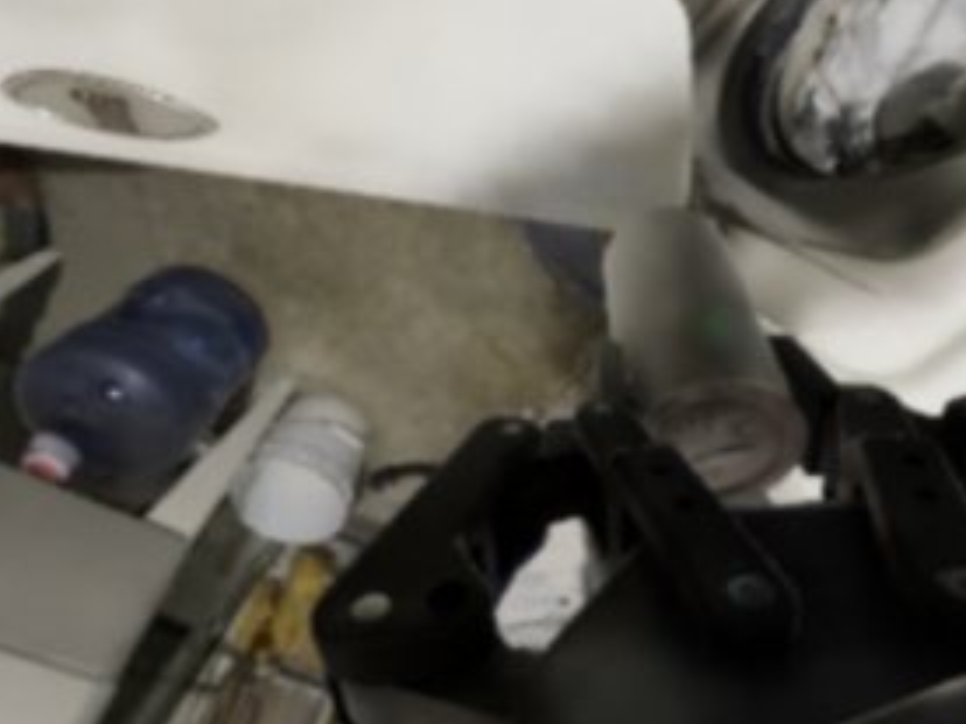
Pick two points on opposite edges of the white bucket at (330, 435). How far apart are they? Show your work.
Real size ≈ 33.5 cm
Opposite edges: (266, 536), (353, 406)
Apparent size = √((353 - 266)² + (536 - 406)²) = 156 px
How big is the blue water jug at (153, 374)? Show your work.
Real size ≈ 49.3 cm
Opposite edges: (21, 466), (256, 304)
Apparent size = √((256 - 21)² + (466 - 304)²) = 285 px
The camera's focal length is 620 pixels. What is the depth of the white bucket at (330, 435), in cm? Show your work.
Depth = focal length × real size / apparent size = 620 × 33.5 / 156 = 133.1 cm
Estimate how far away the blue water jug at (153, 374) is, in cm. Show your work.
Depth = focal length × real size / apparent size = 620 × 49.3 / 285 = 107.2 cm
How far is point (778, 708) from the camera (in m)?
0.067
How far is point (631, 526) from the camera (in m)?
0.104
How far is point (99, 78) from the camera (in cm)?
27.5
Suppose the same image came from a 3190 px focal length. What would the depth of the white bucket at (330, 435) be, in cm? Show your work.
Depth = focal length × real size / apparent size = 3190 × 33.5 / 156 = 685.0 cm
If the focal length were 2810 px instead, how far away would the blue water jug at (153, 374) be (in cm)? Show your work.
Depth = focal length × real size / apparent size = 2810 × 49.3 / 285 = 486.1 cm
